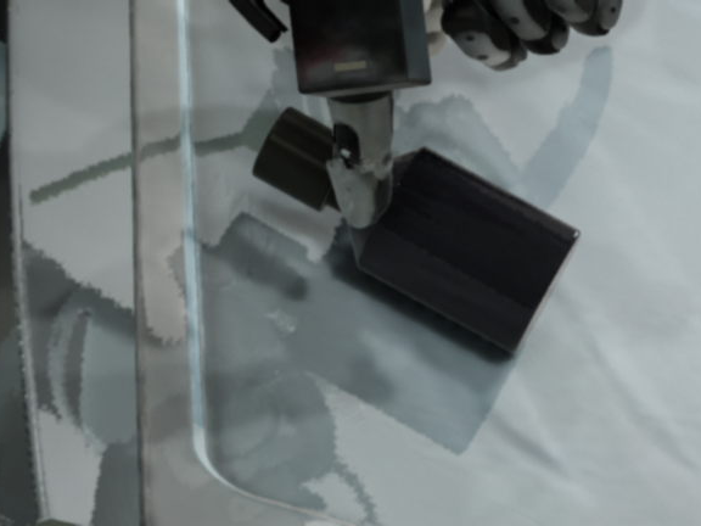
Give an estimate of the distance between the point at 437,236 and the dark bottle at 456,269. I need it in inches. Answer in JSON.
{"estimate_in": 0.4}

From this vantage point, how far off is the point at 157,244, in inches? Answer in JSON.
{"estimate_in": 42.8}

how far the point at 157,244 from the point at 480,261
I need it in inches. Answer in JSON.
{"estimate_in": 3.7}

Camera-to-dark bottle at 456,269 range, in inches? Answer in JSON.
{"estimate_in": 43.2}

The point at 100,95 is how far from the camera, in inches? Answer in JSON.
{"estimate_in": 45.0}

